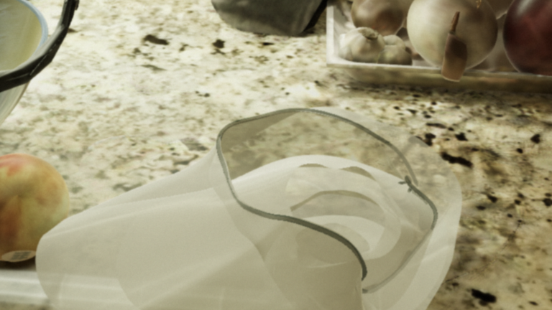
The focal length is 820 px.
In this picture, how far from the camera is the translucent white bag at column 263, row 269? (Unit: inches) Round it.
=> 18 inches.
Looking at this photo, what's the depth of the peach at column 29, row 201? (Unit: inches) Round it.
=> 21 inches.
What distance separates the white onion at column 461, row 14 from the camera? (Unit: inches) Round it.
=> 30 inches.
Measure the straight-line distance from the point at column 523, row 295 to the white onion at column 461, row 14. (Unit: inches) Round it.
=> 12 inches.
Between the peach at column 29, row 201 and the translucent white bag at column 263, row 269, how far is it? (Unit: inches) Round it.
=> 7 inches.
depth of the point at column 1, row 306
(Unit: inches) Round it.
=> 21 inches.
